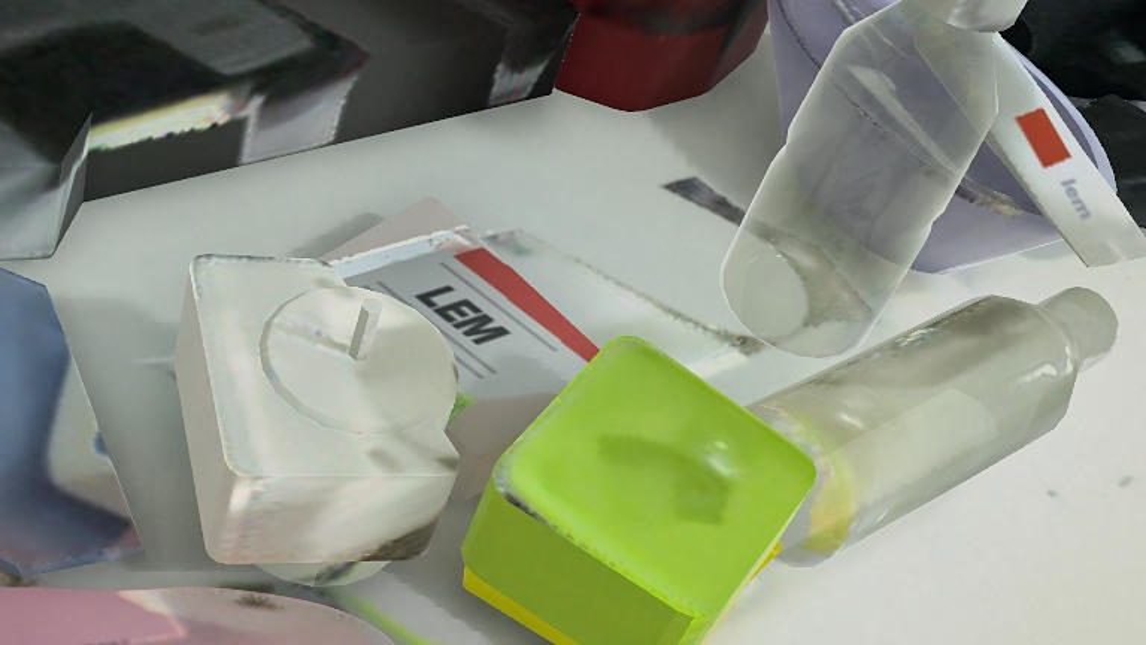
farther object (the white multi socket plug | the white flat strip at pixel (1061, 197)) ... the white flat strip
object width the white multi socket plug ... 5 cm
depth to the clear bottle at pixel (797, 241) ... 41 cm
